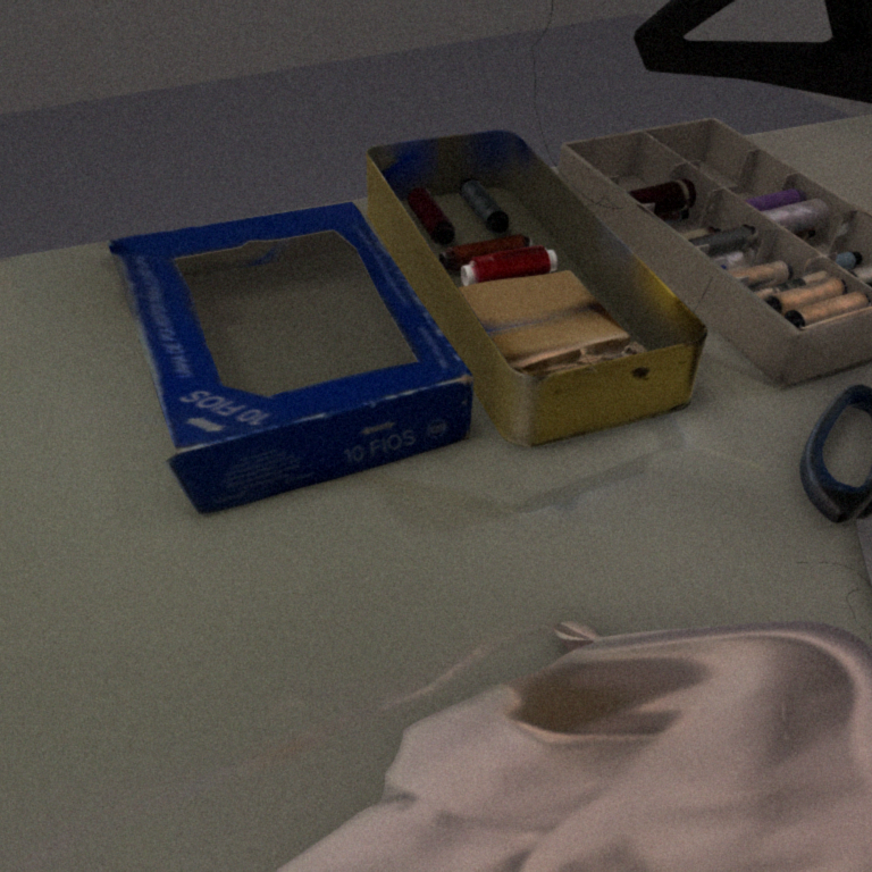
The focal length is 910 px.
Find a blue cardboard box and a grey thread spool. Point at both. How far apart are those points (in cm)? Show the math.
Blue cardboard box: at (292, 340), depth ≈ 44.6 cm
Grey thread spool: at (497, 225), depth ≈ 60.3 cm
Offset in the image plane ≈ 13.9 cm
Depth offset = 60.3 - 44.6 = 15.7 cm
Straight-line distance = sqrt(offset in the image plane^2 + depth offset^2) = sqrt(13.9^2 + 15.7^2) = 21.0 cm
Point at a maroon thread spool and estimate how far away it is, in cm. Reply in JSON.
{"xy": [438, 223], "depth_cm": 57.9}
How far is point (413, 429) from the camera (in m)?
0.430
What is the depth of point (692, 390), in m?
0.473
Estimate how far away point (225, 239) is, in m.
0.516
